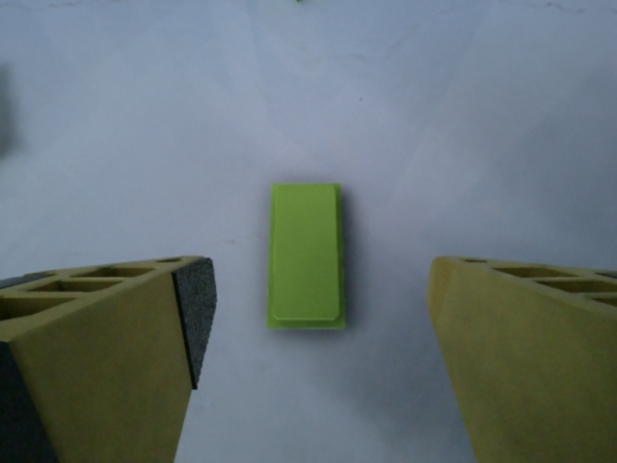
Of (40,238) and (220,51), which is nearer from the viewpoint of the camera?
(40,238)

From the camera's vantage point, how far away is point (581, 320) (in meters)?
0.044

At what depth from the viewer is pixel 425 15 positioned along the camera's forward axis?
0.695 ft

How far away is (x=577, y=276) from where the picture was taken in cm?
6.4

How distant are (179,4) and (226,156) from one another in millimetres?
109

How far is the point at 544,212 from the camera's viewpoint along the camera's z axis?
0.171 m

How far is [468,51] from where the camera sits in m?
0.203

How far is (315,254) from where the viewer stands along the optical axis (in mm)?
149

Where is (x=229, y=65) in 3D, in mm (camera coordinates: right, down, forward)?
(-43, -92, 200)

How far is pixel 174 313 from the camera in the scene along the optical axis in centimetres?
7.1

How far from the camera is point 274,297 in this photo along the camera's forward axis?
0.470 ft

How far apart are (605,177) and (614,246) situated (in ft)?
0.116

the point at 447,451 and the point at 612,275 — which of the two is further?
the point at 447,451

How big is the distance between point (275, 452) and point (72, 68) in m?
0.219

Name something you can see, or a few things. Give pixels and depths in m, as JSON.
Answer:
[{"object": "green toy brick", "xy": [299, 300], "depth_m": 0.143}]

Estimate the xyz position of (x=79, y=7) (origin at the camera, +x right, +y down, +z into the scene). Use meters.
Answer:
(-0.135, -0.133, 0.214)

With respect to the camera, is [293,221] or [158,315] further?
[293,221]

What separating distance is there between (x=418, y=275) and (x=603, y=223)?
0.092m
